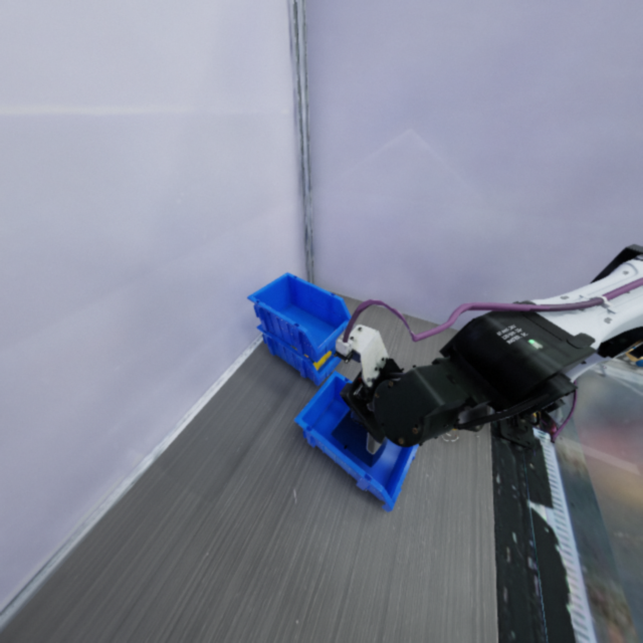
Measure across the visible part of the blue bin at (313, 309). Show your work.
Real size ≈ 17.5 cm
Edge pixels: (280, 337), (315, 285)
Size in pixels = √((315 − 280)² + (337 − 285)²) = 63 px
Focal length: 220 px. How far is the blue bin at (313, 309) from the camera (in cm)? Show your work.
Distance from the camera = focal length × real size / size in pixels = 220 × 17.5 / 63 = 61.1 cm
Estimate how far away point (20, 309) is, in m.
0.288
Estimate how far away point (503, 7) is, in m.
0.396
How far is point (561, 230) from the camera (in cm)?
55.1
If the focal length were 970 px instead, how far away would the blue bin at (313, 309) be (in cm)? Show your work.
Distance from the camera = focal length × real size / size in pixels = 970 × 17.5 / 63 = 269.4 cm
